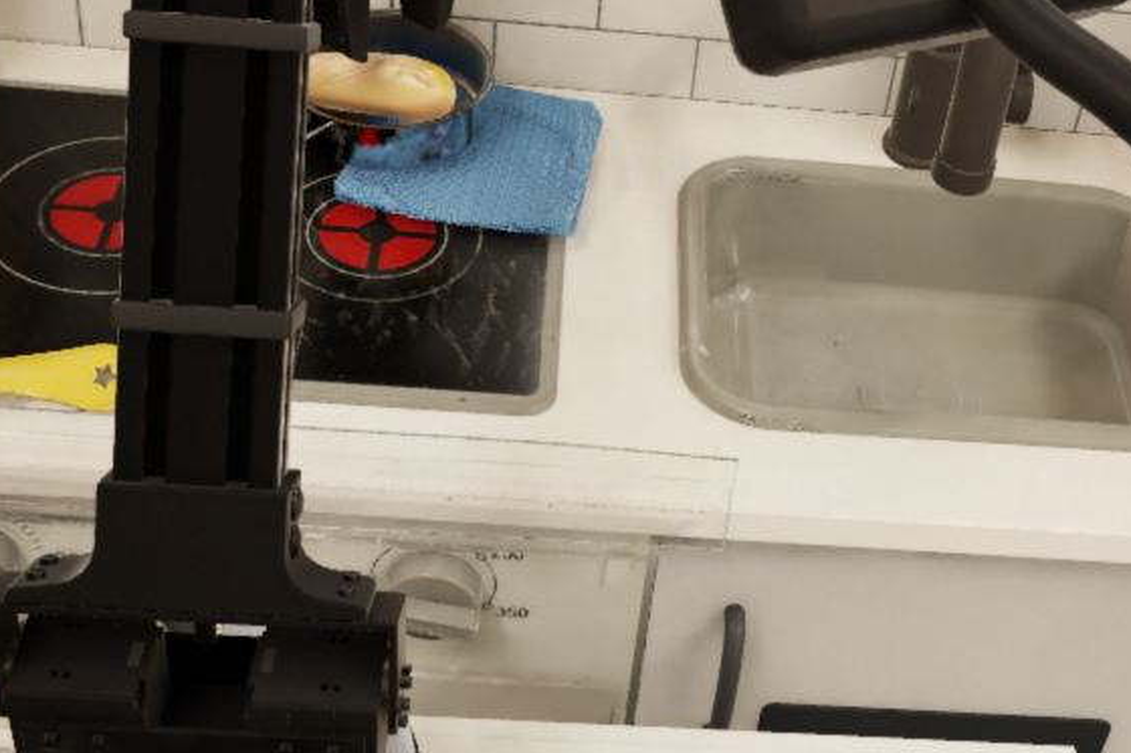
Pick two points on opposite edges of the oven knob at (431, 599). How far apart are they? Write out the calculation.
Physical size ≈ 3.6 cm
Endpoints: (429, 639), (434, 551)
Size in pixels = sqrt((434 - 429)^2 + (639 - 551)^2) = 88 px
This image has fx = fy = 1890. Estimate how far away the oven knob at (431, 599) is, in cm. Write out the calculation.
Distance = focal length * physical size / size in pixels = 1890 * 3.6 / 88 = 77.3 cm
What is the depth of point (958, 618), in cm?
80.3
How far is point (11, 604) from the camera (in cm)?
46.4
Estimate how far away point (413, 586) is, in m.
0.756
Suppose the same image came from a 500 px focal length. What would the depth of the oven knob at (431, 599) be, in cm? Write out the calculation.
Distance = focal length * physical size / size in pixels = 500 * 3.6 / 88 = 20.5 cm
